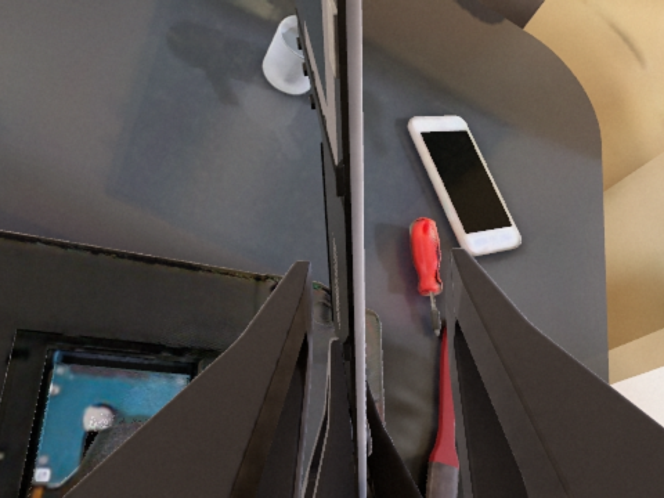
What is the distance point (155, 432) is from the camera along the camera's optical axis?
0.075 metres

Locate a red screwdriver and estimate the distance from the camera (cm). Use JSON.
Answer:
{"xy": [425, 252], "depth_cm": 49.6}

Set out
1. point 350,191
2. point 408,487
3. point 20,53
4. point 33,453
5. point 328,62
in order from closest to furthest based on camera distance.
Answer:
1. point 350,191
2. point 328,62
3. point 408,487
4. point 33,453
5. point 20,53

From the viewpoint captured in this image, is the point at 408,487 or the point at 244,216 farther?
the point at 244,216

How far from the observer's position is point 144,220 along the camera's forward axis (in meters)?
0.427

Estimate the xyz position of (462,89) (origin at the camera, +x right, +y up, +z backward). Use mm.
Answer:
(139, 170, -650)

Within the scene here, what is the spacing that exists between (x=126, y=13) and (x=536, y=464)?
51.6 centimetres

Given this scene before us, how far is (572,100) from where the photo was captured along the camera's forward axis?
737mm

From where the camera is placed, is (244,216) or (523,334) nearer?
(523,334)

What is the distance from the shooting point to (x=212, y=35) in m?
0.530

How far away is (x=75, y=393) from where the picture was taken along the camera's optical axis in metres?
0.328

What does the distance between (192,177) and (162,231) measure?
5.2cm

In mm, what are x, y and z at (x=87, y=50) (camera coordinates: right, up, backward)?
(-181, 147, -470)

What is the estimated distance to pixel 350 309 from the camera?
137mm

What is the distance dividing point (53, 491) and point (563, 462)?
0.306 meters

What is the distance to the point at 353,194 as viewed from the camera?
4.62 inches

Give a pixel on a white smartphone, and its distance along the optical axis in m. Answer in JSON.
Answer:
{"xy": [455, 165], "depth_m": 0.575}

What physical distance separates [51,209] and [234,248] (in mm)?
119

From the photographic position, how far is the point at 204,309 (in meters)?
0.371
